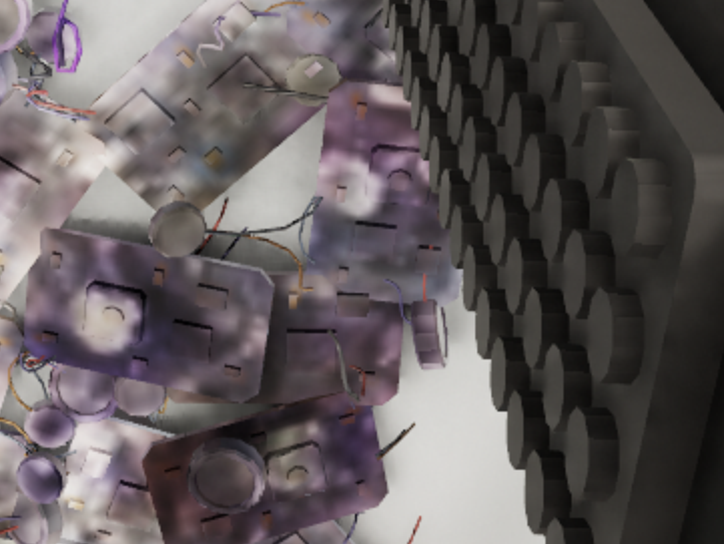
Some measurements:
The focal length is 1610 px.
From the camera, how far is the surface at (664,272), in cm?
5.2
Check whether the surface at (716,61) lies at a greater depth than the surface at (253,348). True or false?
False.
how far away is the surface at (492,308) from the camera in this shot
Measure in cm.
7.2
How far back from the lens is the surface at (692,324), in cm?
5.2
